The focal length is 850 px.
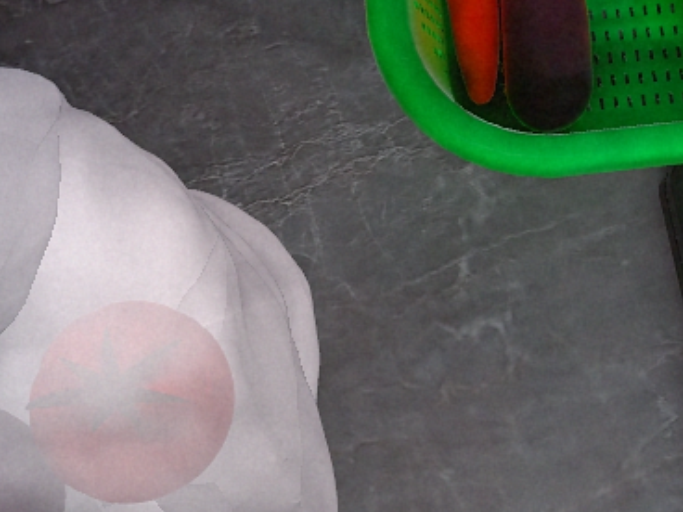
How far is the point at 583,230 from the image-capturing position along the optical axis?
0.386 metres

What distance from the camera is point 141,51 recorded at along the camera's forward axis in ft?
1.384

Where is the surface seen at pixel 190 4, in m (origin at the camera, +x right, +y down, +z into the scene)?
(-0.071, -0.120, 0.424)

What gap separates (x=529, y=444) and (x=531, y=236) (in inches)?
3.76

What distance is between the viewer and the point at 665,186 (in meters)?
0.376

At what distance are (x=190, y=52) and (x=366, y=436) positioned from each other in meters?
0.201

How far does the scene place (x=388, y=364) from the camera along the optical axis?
38.2 centimetres

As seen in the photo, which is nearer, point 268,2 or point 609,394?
point 609,394

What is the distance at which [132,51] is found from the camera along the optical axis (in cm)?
42.2

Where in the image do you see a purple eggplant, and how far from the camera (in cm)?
[528,2], 36.7 cm

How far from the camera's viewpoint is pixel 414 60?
30.5 cm

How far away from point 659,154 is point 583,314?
10.7 centimetres

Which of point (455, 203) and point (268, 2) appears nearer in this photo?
point (455, 203)

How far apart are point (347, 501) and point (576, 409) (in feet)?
0.363

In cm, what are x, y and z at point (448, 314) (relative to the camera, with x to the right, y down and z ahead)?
(4.9, 2.7, 38.4)

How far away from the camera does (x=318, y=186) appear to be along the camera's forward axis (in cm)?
40.1

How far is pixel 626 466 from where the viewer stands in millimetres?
364
